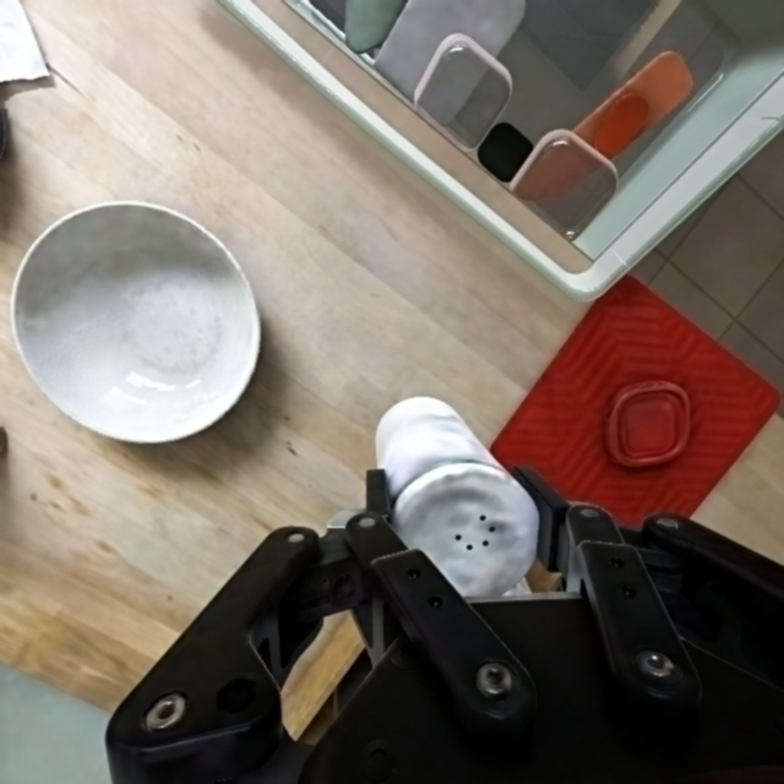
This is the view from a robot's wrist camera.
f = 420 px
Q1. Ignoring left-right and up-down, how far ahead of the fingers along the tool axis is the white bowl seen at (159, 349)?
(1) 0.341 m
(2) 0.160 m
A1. (2)

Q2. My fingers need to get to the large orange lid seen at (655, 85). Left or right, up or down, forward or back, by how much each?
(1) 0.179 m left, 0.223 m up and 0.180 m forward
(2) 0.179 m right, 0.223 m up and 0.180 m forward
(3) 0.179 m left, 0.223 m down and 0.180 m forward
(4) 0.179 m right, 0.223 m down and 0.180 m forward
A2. (2)

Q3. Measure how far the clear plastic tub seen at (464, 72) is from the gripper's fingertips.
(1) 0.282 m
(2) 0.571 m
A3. (1)

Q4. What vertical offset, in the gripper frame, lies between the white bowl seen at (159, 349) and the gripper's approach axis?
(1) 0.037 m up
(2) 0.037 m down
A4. (1)

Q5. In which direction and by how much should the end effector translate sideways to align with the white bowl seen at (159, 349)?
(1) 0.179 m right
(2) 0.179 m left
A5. (2)

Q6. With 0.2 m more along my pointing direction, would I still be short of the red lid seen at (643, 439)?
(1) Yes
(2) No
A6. (2)

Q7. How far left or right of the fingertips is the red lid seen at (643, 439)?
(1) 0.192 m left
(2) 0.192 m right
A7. (2)

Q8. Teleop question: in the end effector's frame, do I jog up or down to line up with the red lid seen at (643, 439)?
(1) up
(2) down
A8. (2)

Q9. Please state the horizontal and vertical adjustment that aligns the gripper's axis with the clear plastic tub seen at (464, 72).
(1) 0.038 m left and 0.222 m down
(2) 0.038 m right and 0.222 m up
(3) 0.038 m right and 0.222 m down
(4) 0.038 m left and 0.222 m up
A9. (2)

